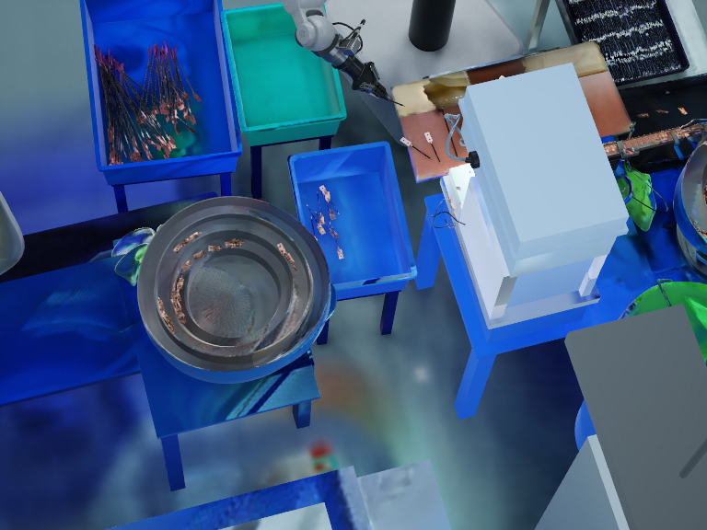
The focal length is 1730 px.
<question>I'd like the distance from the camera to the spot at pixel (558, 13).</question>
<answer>5.85 meters</answer>
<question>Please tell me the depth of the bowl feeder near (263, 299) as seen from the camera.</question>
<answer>4.50 meters</answer>
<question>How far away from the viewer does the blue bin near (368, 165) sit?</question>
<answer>5.11 meters</answer>
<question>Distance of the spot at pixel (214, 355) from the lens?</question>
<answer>4.35 meters</answer>
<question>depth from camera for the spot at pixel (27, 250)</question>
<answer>5.11 meters</answer>
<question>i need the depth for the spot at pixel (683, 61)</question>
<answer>5.21 meters</answer>
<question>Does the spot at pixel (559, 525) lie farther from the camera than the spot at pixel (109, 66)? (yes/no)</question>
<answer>no</answer>
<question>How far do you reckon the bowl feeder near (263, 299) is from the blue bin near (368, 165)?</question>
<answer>0.77 meters</answer>
